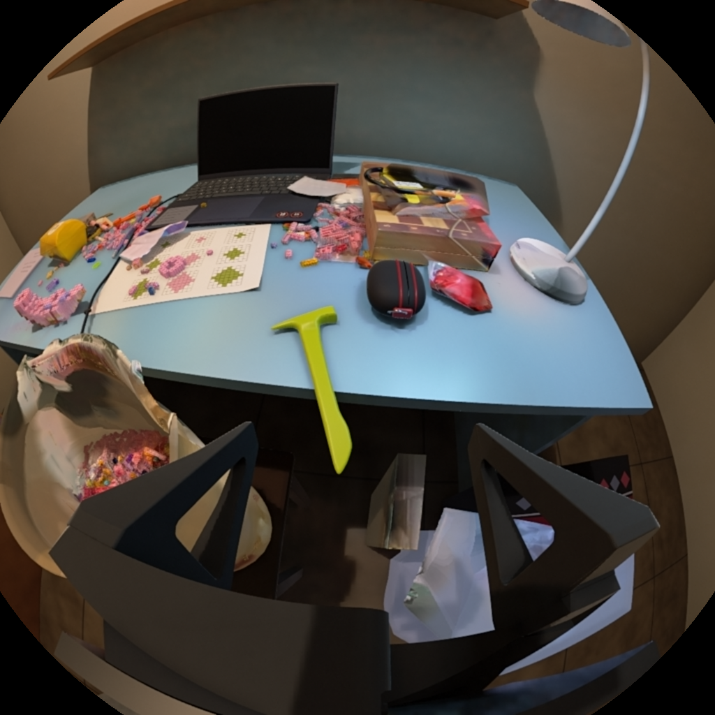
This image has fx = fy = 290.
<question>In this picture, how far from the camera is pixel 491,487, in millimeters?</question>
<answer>93 millimeters</answer>
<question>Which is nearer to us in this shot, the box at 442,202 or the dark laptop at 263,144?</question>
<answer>The box</answer>
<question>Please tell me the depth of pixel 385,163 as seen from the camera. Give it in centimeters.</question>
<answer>50.4 centimeters</answer>
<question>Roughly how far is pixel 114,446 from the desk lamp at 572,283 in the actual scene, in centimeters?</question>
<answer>77.3 centimeters</answer>
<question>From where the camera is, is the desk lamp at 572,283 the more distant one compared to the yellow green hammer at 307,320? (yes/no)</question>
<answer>Yes</answer>
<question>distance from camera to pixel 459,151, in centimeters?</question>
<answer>65.1 centimeters</answer>
